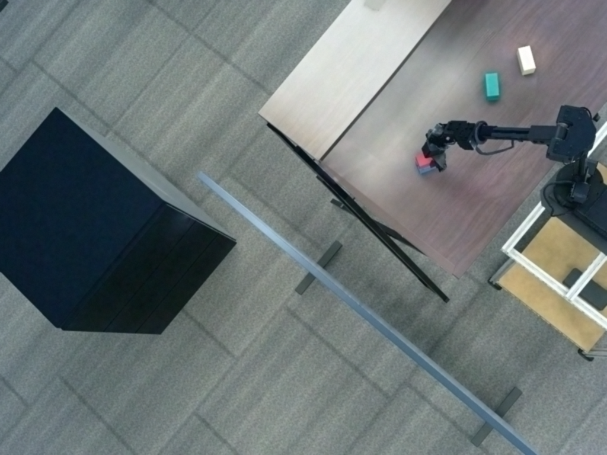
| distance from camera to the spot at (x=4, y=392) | 253 cm |
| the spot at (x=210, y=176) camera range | 253 cm |
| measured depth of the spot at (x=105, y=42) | 272 cm |
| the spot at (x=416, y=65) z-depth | 170 cm |
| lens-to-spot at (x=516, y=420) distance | 218 cm |
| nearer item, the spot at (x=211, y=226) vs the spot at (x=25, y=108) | the spot at (x=211, y=226) |
